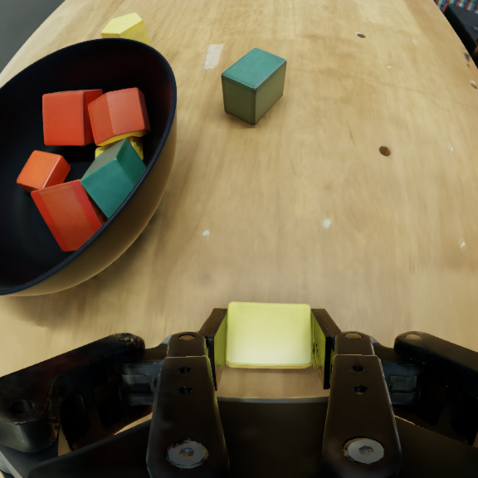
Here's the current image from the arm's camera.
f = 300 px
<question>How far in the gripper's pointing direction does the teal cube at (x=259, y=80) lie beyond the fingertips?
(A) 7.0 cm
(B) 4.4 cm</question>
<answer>B</answer>
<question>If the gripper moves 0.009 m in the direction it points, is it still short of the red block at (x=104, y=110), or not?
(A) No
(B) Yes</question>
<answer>B</answer>
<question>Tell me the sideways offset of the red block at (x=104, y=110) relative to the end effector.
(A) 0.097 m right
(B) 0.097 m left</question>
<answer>B</answer>
